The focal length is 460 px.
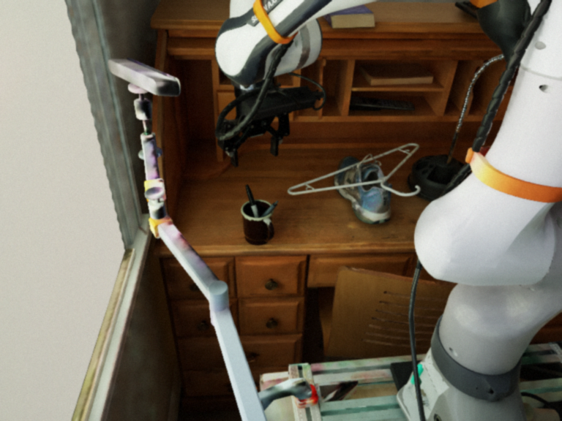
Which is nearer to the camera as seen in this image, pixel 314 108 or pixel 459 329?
pixel 459 329

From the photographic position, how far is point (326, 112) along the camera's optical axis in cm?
129.5

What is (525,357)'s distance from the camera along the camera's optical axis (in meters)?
0.812

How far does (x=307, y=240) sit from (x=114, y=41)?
0.594 metres

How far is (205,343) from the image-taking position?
1291 millimetres

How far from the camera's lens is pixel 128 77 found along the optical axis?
2.198 feet

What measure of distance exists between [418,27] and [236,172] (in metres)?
0.605

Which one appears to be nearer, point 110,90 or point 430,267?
point 430,267

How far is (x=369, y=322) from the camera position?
107.6 centimetres

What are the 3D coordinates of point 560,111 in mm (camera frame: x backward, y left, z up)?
(-418, -253, 90)

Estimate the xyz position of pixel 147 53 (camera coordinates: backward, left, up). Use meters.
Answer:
(-1.192, 0.345, 0.406)

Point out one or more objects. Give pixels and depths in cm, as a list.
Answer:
- black slab (375, 107): 129.5 cm
- book (402, 74): 126.5 cm
- dark brown mug (258, 234): 105.2 cm
- white clothes hanger (382, 179): 113.6 cm

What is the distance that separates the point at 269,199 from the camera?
4.031 feet

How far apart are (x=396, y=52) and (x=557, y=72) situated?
75.3 centimetres

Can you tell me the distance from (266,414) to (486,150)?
0.526 meters

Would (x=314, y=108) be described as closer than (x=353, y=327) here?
Yes

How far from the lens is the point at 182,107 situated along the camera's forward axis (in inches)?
50.45

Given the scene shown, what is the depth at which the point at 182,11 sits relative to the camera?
1.123 m
